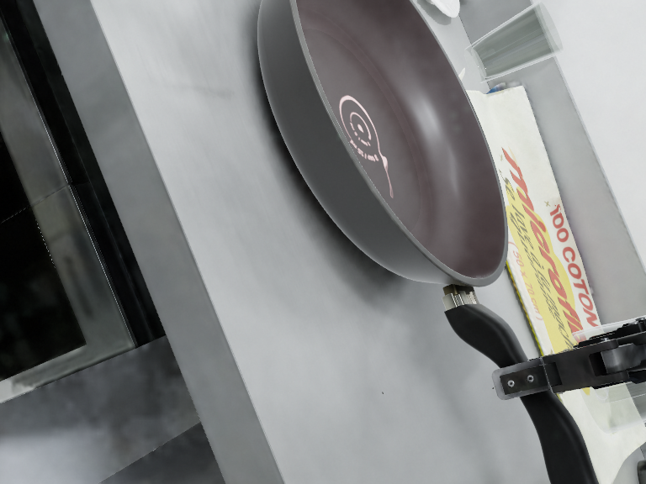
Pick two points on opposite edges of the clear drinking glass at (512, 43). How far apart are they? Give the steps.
Real size ≈ 13.2 cm
Opposite edges: (467, 65), (555, 24)
Size in pixels = √((555 - 467)² + (65 - 24)²) = 97 px
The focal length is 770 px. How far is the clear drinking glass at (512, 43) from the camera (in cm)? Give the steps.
Depth = focal length × real size / size in pixels = 770 × 13.2 / 97 = 104.8 cm
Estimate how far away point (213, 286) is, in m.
0.416
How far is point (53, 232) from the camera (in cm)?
52.0
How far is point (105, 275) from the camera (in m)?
0.506
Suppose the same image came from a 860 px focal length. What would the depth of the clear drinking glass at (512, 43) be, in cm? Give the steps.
Depth = focal length × real size / size in pixels = 860 × 13.2 / 97 = 117.0 cm
